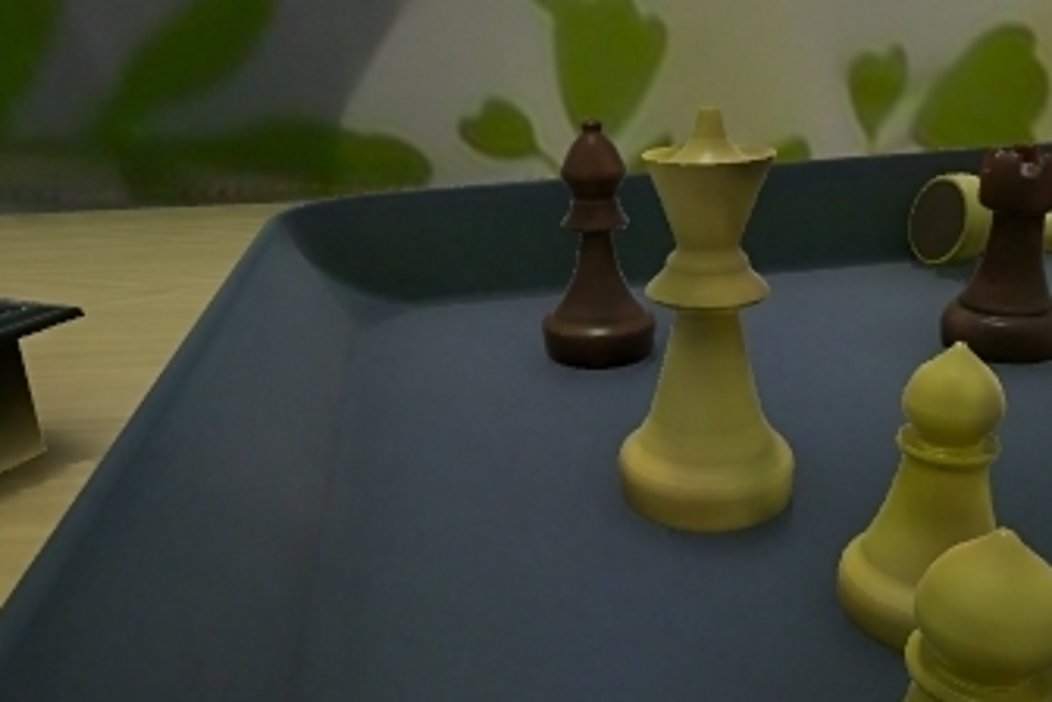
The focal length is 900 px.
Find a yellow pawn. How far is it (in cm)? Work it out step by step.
Position in the image: (956, 443)
Edge pixels: (880, 643), (985, 363)
Apparent size = sqrt((985 - 880)**2 + (643 - 363)**2) = 299 px
Physical size ~ 3.4 cm
Depth = focal length * physical size / apparent size = 900 * 3.4 / 299 = 10.2 cm
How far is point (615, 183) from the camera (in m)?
0.181
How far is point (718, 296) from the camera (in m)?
0.121
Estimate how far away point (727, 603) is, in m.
0.114
